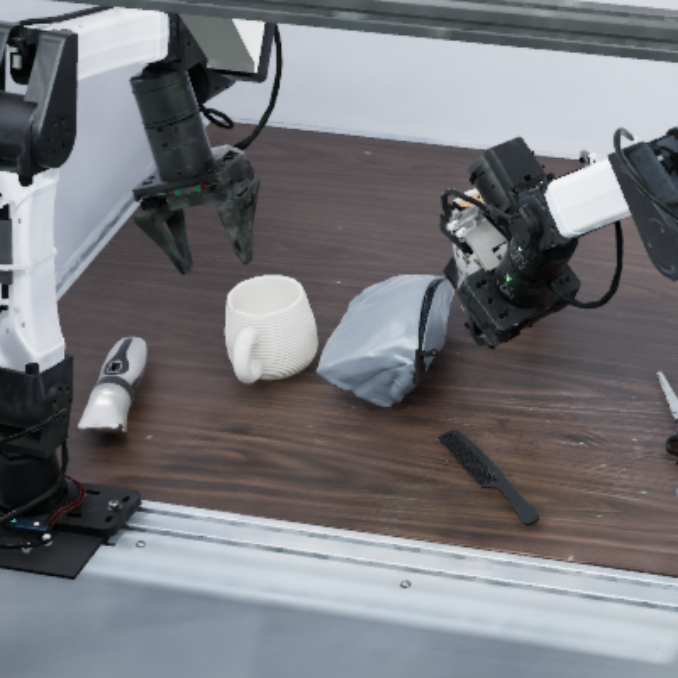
If I drew a straight line from the white mug at 266,311 to the black comb at 473,458, how long would it be? (in centimeters) Roughly is fine.
33
If you measured straight from the spot at 251,211 to the spot at 397,650 with a ruler, what would you get? (in centimeters) Roughly is fine.
57
what is distance of the grey blue pouch at 385,365 to the camera
(in centimeters) Roughly is fine.
415
Can you tell how far the white mug at 266,311 is from the camera? (in centimeters) Roughly is fine.
430
distance camera the black comb at 473,458
(in centimeters) Roughly is fine.
409
Depth-wise, which is further back, the spot at 109,244 or the spot at 621,636?
spot at 109,244
How far away does the spot at 478,244 sit from the point where this was shot? (in centimeters) Roughly is fine.
408
Tell me the distance from the camera to the spot at 475,658. (in centimeters) Roughly is fine.
382
